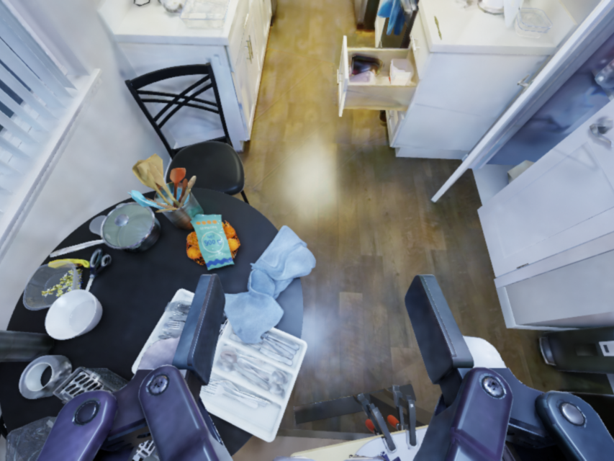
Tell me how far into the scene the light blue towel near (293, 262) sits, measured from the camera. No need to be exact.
Around 99 cm.
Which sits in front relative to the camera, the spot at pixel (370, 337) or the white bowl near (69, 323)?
The nearer one is the white bowl near (69, 323).
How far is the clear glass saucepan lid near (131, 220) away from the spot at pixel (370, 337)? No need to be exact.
I'd say 141 cm.
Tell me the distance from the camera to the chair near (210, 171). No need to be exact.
Estimated at 154 cm.
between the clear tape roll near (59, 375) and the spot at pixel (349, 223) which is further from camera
the spot at pixel (349, 223)
